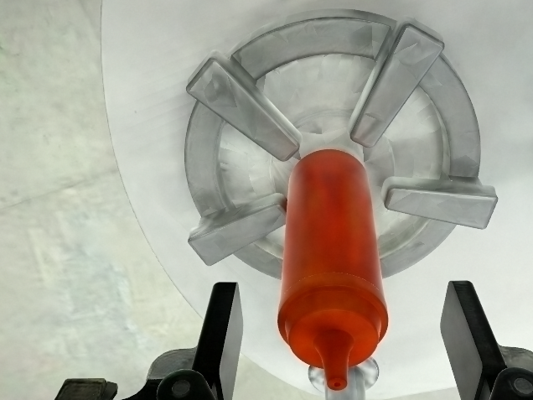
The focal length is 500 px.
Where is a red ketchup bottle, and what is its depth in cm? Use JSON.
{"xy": [339, 211], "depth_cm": 17.4}
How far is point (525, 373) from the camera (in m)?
0.12
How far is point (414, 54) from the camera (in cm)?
17.7
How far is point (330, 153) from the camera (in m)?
0.21
